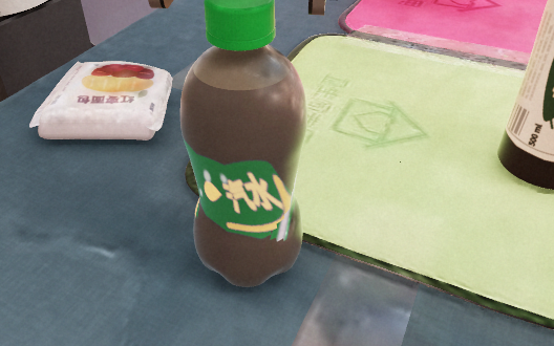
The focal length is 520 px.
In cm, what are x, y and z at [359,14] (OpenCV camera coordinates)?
(9.4, -18.2, 60.4)

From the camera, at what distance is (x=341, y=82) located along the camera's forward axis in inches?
18.94

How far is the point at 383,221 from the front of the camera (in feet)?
1.113

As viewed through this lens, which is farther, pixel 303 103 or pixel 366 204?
pixel 366 204

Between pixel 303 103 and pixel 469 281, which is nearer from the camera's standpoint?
pixel 303 103

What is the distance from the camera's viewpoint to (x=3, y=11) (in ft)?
1.952

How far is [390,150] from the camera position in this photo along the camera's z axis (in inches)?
15.73

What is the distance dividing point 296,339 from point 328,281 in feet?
0.143

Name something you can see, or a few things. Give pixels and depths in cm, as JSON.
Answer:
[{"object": "white snack packet", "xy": [96, 89], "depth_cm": 42.1}, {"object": "dark drink bottle", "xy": [254, 191], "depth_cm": 25.2}]

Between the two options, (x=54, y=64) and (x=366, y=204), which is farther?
(x=54, y=64)

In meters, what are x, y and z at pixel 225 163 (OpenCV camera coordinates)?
(-0.024, -0.005, 0.238)

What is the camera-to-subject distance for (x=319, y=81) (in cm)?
48.2

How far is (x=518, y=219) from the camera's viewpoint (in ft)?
1.121

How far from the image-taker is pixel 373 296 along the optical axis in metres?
0.296

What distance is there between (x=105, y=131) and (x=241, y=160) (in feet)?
0.672

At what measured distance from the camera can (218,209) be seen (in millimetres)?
266

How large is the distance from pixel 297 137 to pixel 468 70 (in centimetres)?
31.7

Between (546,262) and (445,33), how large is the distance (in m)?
0.324
